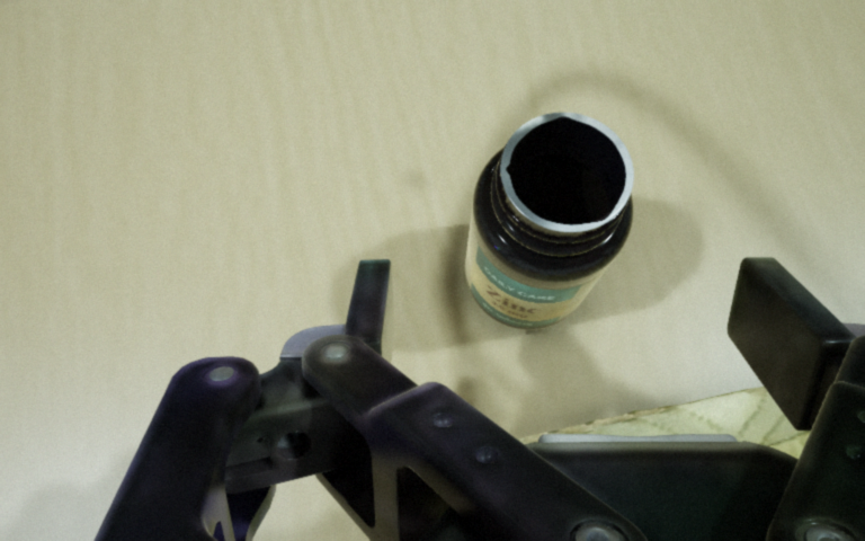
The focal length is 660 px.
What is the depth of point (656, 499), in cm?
8.7
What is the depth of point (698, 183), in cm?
26.7
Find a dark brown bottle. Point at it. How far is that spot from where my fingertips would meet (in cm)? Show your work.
Where the fingertips would meet: at (552, 273), depth ≈ 17.1 cm
Dark brown bottle: at (527, 265), depth ≈ 18.5 cm
Ahead = object depth - fingertip depth = 18.5 - 17.1 = 1.4 cm
Right of the fingertips ≈ -0.4 cm
Down from the fingertips ≈ -0.2 cm
Distance = √(ahead² + right² + down²) = √(1.4² + (-0.4)² + (-0.2)²) = 1.5 cm
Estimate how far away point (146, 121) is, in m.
0.278
